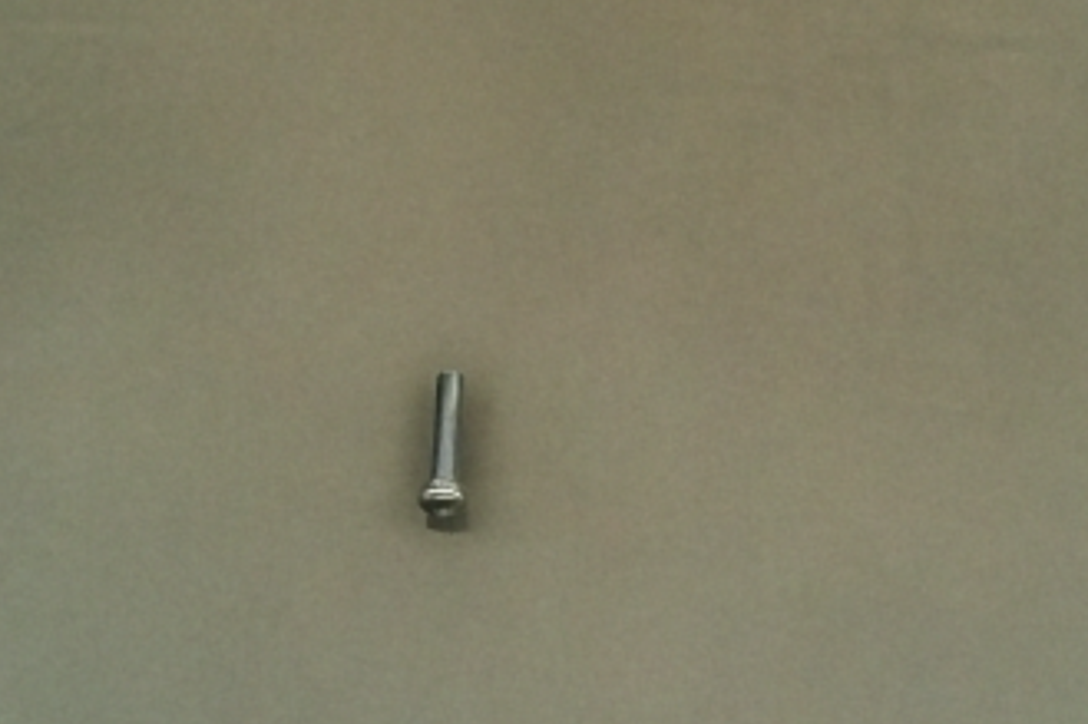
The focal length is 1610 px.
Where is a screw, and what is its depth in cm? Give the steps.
Location: (451, 490)
Endpoints: (443, 371), (443, 518)
Size in pixels = 518 − 371 = 147 px
Physical size ≈ 2.9 cm
Distance from the camera = focal length × physical size ÷ size in pixels = 1610 × 2.9 ÷ 147 = 31.8 cm
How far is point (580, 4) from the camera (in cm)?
37.1
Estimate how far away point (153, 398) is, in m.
0.318
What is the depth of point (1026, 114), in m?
0.354
